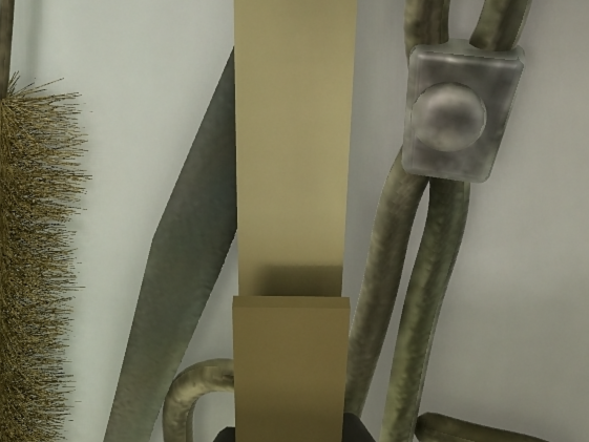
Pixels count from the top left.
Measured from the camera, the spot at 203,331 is 0.139 m away.
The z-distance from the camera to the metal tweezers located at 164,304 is 0.126 m.
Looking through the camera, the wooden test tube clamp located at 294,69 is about 0.084 m away.
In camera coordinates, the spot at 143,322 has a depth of 0.130 m.
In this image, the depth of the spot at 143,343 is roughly 0.132 m.
